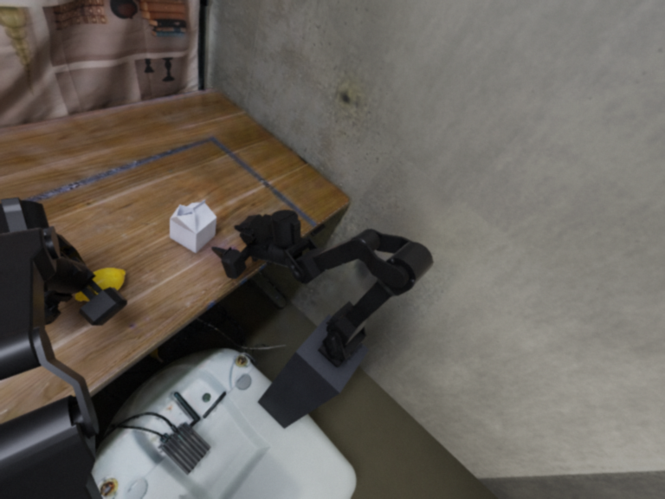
Estimate depth: the white milk carton near (190, 217). Tell me briefly.
Around 70.6 cm.
What's the distance to point (106, 4) from the camera position? Tell me briefly.
It's roughly 82.9 cm from the lens.
Along the viewing direction, how far away is point (304, 127)? Tell me briefly.
Roughly 110.5 cm from the viewpoint.
whats closer to the camera point (447, 407) or point (339, 60)
Tell me briefly.
Closer: point (339, 60)
Quick one: depth of point (584, 463)? Tell me briefly.
Looks like 111.5 cm.
depth of point (242, 183)
Tell me briefly.
Estimated at 99.6 cm.
